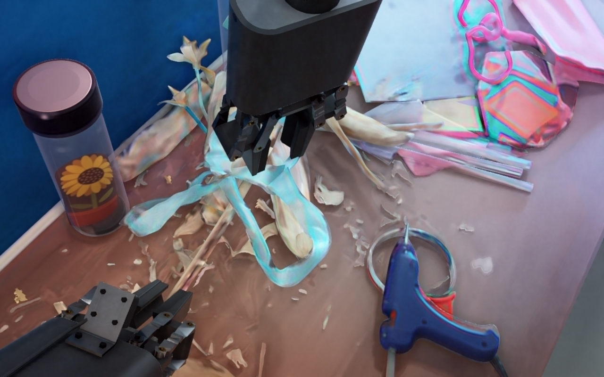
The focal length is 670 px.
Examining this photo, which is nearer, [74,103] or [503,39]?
[74,103]

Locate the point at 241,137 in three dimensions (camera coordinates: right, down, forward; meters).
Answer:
(-0.044, -0.037, 0.485)

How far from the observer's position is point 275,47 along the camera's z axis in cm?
38.5

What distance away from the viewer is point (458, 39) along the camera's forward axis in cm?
89.7

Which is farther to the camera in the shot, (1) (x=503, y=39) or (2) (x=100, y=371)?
(1) (x=503, y=39)

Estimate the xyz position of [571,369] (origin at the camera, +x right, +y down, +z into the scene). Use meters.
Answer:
(0.572, 0.385, 1.412)

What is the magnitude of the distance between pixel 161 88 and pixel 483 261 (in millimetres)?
416

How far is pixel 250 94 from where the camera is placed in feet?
1.417

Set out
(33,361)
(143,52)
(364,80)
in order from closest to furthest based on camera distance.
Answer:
(33,361), (143,52), (364,80)

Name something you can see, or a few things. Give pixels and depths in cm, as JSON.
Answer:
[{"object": "pale cream note", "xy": [462, 113], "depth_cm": 81.6}, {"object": "blue glue gun", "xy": [422, 321], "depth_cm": 62.5}, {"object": "coral packet", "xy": [511, 111], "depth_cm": 81.2}, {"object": "light blue ribbon", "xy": [160, 212], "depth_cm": 66.2}]

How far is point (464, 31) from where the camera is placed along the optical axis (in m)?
0.908

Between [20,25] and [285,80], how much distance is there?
0.273m

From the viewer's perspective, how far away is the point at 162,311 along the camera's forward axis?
532mm

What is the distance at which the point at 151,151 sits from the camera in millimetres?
752

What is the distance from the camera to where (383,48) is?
0.871 meters

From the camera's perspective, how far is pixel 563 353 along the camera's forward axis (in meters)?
1.433

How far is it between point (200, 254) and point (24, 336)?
0.659ft

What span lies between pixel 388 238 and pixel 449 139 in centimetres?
15.4
